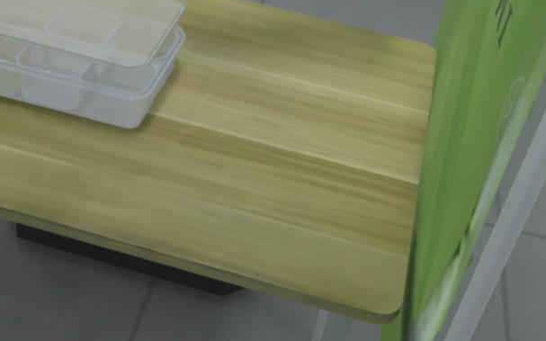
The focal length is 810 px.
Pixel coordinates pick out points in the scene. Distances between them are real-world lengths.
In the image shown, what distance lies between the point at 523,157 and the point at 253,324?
3.474 feet

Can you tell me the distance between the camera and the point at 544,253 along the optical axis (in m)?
2.093

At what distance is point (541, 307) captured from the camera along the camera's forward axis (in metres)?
1.947

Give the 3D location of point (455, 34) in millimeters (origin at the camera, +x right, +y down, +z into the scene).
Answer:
(247, -184, 1106)

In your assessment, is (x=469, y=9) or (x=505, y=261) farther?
(x=469, y=9)

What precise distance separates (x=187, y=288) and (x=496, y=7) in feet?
3.799

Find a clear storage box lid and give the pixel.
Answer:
[60,1]

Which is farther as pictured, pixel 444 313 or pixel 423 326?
pixel 423 326

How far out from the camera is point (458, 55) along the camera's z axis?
101.8 cm

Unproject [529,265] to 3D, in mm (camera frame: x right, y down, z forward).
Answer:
(637, 237, 2049)

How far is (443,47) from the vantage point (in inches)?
49.04

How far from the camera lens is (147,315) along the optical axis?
1.754m

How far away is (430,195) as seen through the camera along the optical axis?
0.961 metres

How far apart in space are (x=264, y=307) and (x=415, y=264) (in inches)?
36.48

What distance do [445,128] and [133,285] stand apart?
1.030 m

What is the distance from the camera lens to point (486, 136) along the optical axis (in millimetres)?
754

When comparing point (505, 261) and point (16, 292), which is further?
point (16, 292)

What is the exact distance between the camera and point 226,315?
5.861 ft
